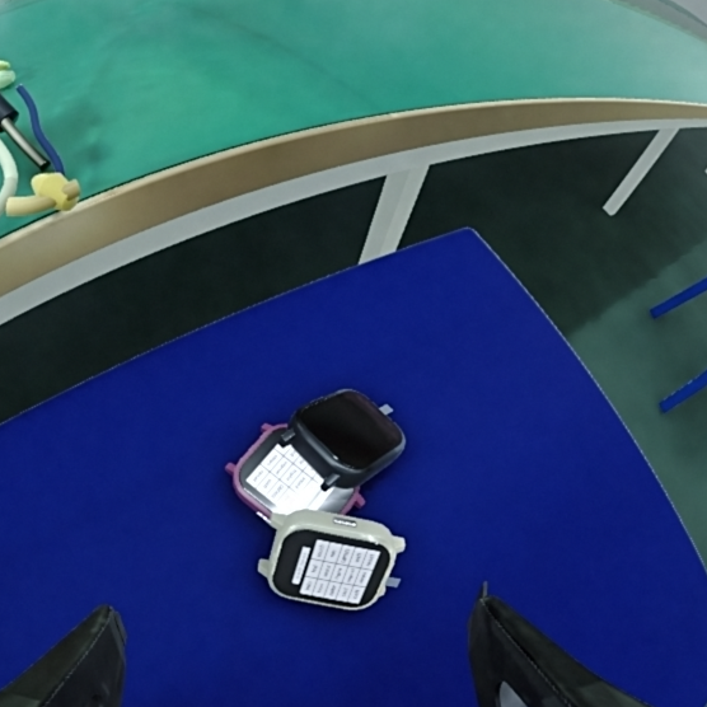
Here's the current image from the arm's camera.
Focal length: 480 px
Camera-wise, the point at (258, 488) or the point at (506, 628), which is closer? Reply in plain English.
Answer: The point at (506, 628) is closer to the camera.
From the camera's point of view, is the cream watch at (326, 574) or the point at (158, 380) farther away? Reply in plain English.
Answer: The point at (158, 380).
I'm trying to tell which is farther from the camera, the point at (403, 352) or the point at (165, 472). Reply in plain English.
Answer: Probably the point at (403, 352).
Work out how far the point at (352, 519) is from the camera's viewpoint. Reply in plain English.
Answer: Estimated at 17.6 cm.
